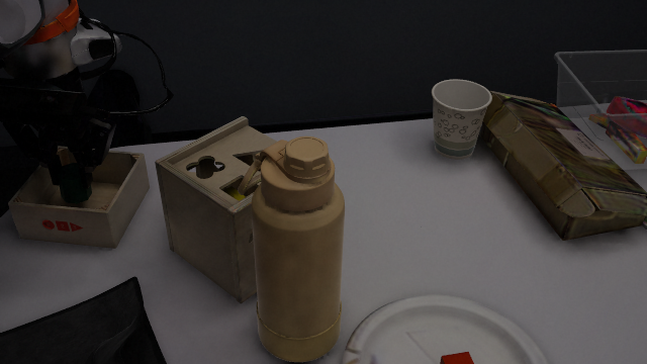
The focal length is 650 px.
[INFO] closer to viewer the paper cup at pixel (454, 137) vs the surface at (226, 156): the surface at (226, 156)
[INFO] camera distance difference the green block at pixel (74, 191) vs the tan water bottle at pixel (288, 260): 25.3 cm
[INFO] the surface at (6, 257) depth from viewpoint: 83.2 cm
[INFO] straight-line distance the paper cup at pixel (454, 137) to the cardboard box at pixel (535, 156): 12.7 cm
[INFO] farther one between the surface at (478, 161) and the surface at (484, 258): the surface at (478, 161)
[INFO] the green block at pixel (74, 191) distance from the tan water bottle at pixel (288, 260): 39.6 cm
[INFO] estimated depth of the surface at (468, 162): 101.4 cm
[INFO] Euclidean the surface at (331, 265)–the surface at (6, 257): 45.5 cm
